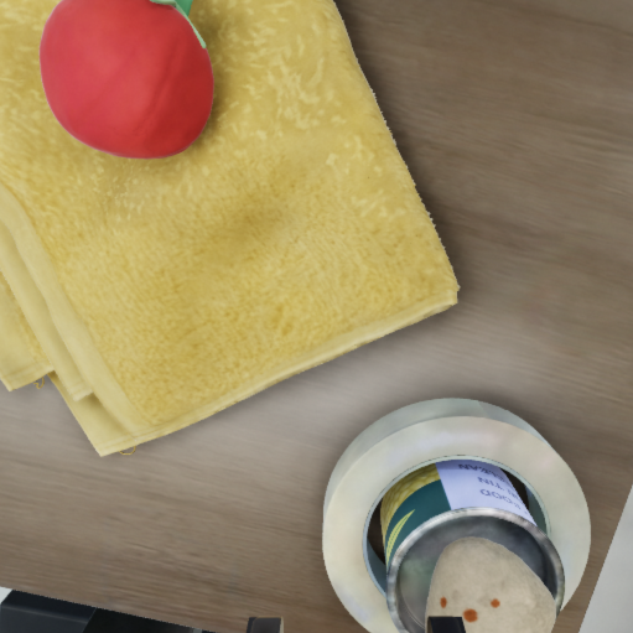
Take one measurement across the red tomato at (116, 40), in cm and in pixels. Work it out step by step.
Actual size ≈ 4.8 cm
Endpoints: (40, 39), (204, 43)
Size in pixels = sqrt((204 - 40)^2 + (43 - 39)^2) = 164 px
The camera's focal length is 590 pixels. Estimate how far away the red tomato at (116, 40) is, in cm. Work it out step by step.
Distance = focal length * actual size / size in pixels = 590 * 4.8 / 164 = 17.3 cm
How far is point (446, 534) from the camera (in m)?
0.225
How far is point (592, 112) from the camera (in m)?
0.241
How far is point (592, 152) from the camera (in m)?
0.244
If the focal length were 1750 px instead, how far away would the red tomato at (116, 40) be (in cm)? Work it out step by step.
Distance = focal length * actual size / size in pixels = 1750 * 4.8 / 164 = 51.2 cm
